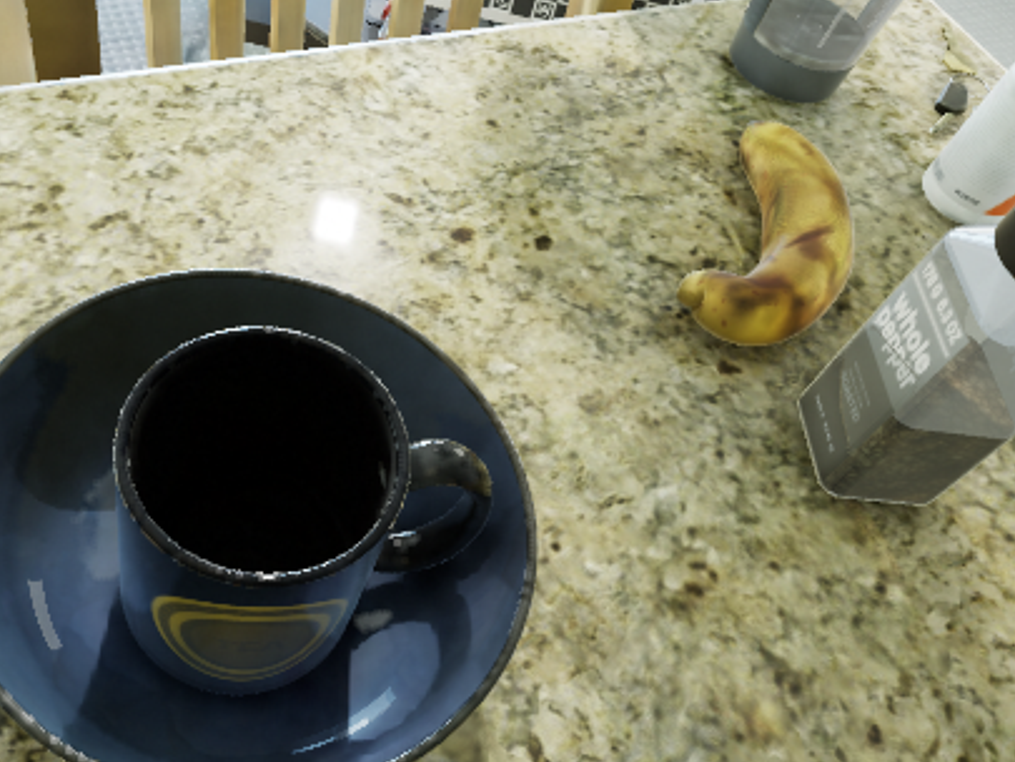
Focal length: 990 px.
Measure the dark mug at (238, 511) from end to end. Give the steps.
Real span ~ 10.7 cm
Endpoints: (122, 604), (389, 393)
Span in pixels = sqrt((389 - 122)**2 + (604 - 393)**2) = 340 px
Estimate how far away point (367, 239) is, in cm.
47.6
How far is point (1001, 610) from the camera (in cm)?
41.3
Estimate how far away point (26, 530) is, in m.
0.336
